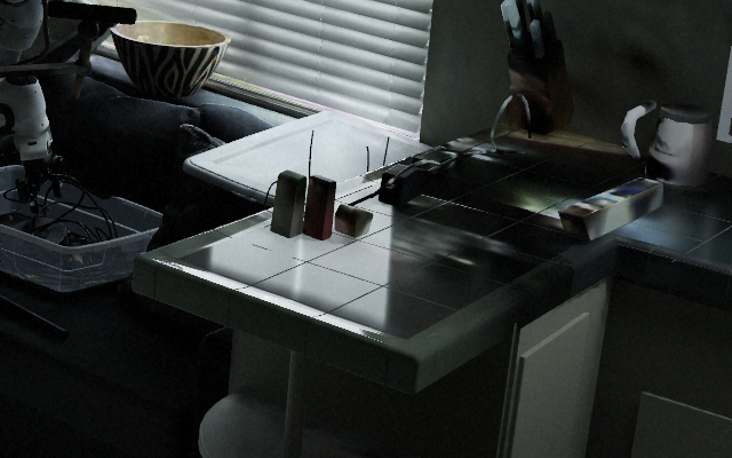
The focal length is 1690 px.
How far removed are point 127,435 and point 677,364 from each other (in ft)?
3.707

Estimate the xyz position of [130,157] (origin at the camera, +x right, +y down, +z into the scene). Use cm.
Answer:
(-58.4, -17.8, 418.8)

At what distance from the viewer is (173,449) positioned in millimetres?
3394

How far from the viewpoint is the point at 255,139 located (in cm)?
396.9

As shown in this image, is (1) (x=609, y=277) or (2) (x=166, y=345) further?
(2) (x=166, y=345)

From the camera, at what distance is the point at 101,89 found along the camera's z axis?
438.7 cm

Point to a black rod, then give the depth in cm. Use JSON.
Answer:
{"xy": [49, 326], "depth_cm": 366.8}

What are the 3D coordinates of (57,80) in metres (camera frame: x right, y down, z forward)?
(-0.816, -0.392, 4.462)

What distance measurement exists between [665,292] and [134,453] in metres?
1.138

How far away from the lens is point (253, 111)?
4.320 m

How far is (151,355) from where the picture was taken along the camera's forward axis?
3.642 metres

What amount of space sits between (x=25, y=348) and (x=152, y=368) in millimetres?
281

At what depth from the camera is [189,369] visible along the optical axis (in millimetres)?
3595

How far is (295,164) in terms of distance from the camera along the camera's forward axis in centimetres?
387.6

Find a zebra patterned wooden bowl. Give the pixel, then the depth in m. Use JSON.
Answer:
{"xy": [170, 47], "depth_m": 4.228}

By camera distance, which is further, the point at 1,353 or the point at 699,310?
the point at 1,353

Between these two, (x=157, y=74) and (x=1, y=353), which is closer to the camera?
(x=1, y=353)

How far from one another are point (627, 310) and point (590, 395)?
0.609 feet

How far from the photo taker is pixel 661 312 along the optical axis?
312.5 cm
